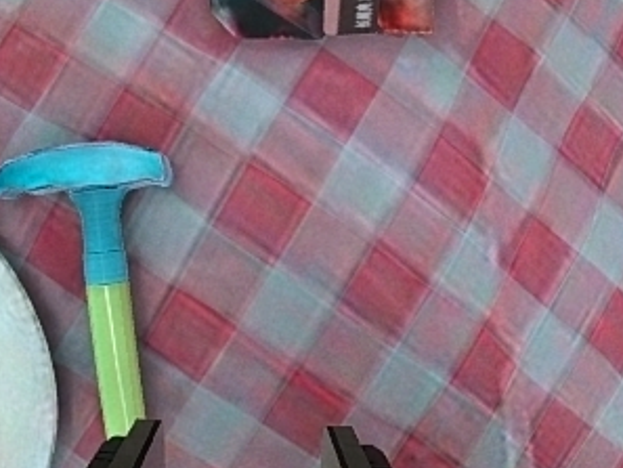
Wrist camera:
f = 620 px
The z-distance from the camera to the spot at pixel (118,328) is 234 millimetres.
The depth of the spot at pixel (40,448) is 233 millimetres.
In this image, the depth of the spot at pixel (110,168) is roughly 236 millimetres.
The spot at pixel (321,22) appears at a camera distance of 253 millimetres.
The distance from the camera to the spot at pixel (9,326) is 235 millimetres.
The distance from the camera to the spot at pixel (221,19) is 249 millimetres.
